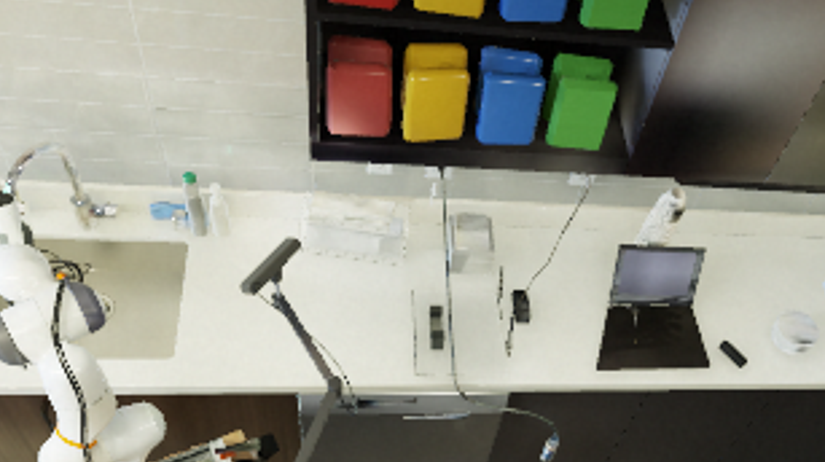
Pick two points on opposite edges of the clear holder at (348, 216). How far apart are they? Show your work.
Actual span ≈ 30.6 cm
Edges: (301, 219), (408, 235)
Span in pixels = √((408 − 301)² + (235 − 219)²) = 108 px
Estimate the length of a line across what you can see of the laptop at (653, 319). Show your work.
Actual span ≈ 37.7 cm
Edges: (653, 245), (653, 370)
Span in pixels = 370 − 245 = 125 px
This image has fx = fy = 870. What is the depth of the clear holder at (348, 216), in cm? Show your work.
Distance = focal length × actual span ÷ span in pixels = 870 × 30.6 ÷ 108 = 246.5 cm
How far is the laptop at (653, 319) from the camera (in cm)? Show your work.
Distance = focal length × actual span ÷ span in pixels = 870 × 37.7 ÷ 125 = 262.4 cm
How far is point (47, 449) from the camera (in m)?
1.835
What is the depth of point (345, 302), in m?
2.533
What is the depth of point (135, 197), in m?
2.504
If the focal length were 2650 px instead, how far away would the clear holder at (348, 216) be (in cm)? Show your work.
Distance = focal length × actual span ÷ span in pixels = 2650 × 30.6 ÷ 108 = 750.8 cm
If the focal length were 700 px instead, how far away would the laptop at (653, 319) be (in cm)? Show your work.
Distance = focal length × actual span ÷ span in pixels = 700 × 37.7 ÷ 125 = 211.1 cm
